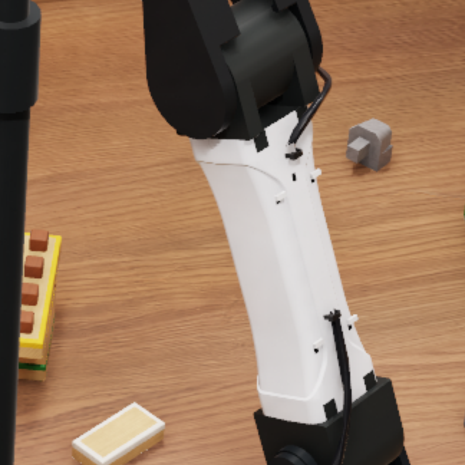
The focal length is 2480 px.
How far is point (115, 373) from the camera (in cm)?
183.4
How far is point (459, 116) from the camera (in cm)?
212.0
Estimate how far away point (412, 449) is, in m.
1.785
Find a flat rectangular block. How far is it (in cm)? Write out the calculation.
Pixel: (131, 422)
Endpoints: (81, 463), (154, 416)
Size in pixels = sqrt((154 - 81)^2 + (463 - 416)^2) = 87 px
Actual size ≈ 6.5 cm
Depth = focal length * actual size / size in pixels = 2480 * 6.5 / 87 = 185.3 cm
